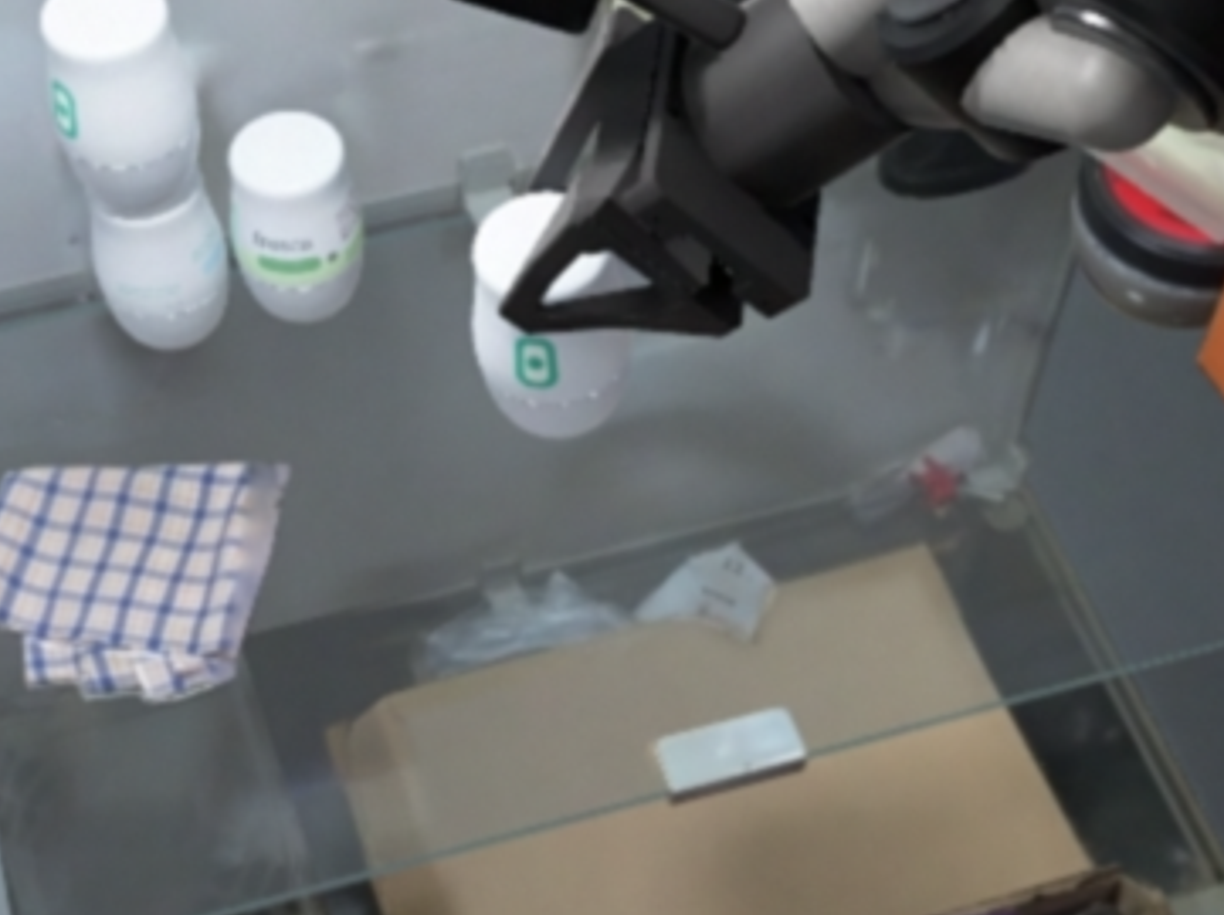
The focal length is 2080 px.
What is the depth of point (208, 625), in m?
0.80
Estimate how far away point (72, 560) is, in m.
0.82
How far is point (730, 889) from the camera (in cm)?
106.1
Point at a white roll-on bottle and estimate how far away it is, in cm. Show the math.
Location: (306, 184)
Opposite edges: (296, 111), (296, 287)
Apparent span = 287 - 111 = 176 px
Physical span: about 6.9 cm
Depth = focal length * physical span / apparent span = 2080 * 6.9 / 176 = 81.5 cm
